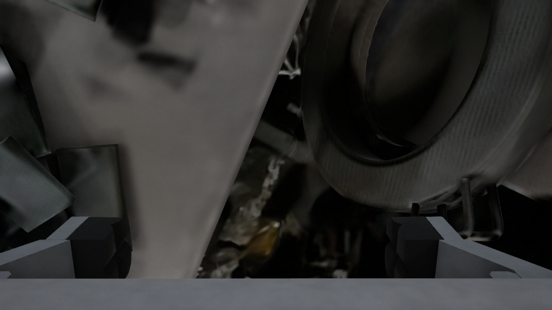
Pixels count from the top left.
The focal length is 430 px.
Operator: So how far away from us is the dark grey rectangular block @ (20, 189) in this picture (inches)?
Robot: 8.5 in.
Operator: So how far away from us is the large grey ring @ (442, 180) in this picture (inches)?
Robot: 21.4 in.
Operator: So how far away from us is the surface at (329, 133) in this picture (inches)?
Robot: 30.5 in.
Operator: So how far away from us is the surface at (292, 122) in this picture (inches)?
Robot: 35.5 in.
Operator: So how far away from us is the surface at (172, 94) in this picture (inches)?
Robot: 9.3 in.
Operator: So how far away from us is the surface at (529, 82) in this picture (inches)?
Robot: 18.0 in.
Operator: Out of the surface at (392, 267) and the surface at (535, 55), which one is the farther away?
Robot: The surface at (535, 55).
